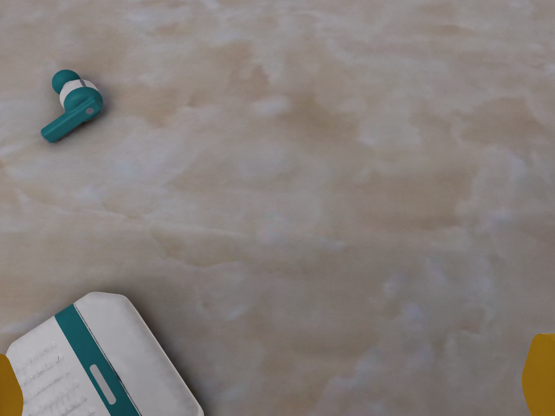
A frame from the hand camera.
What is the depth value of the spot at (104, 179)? Around 21.2cm.
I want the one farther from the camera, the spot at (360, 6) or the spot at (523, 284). The spot at (360, 6).
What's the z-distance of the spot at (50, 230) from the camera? Around 20.0cm.
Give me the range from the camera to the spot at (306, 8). Around 26.4cm.
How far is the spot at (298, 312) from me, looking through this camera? Around 18.4cm.
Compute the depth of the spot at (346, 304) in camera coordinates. Around 18.5cm.
